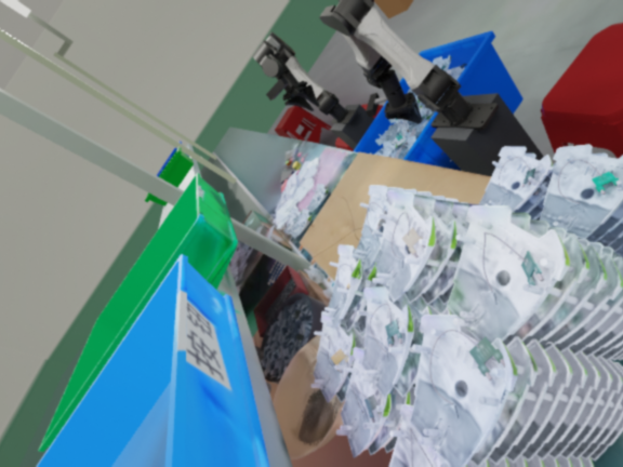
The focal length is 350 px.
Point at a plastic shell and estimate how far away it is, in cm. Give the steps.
Pixel: (482, 312)
Edges: (470, 332), (523, 229)
Span in the image = √((523 − 470)² + (332 − 229)²) = 116 px
Actual span ≈ 10.1 cm
Distance from the camera = focal length × actual span / span in the image = 350 × 10.1 / 116 = 30.5 cm
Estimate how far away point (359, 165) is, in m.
1.19
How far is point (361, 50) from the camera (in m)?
0.94
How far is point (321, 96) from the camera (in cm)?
148.3
